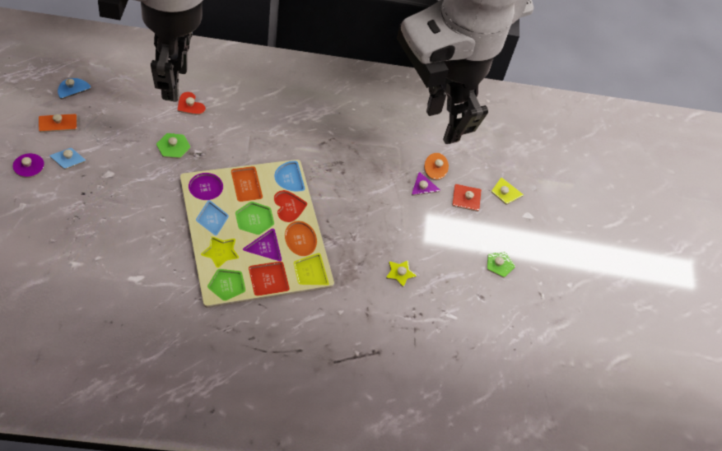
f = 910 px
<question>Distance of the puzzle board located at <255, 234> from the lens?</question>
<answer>Somewhere near 1.28m.</answer>
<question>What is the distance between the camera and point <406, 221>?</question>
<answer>Looks like 1.34m.</answer>
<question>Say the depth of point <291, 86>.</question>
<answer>Roughly 1.46m from the viewpoint.</answer>
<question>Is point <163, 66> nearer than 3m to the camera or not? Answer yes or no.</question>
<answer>Yes.</answer>
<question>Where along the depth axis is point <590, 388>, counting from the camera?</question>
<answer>It's 1.22m away.</answer>
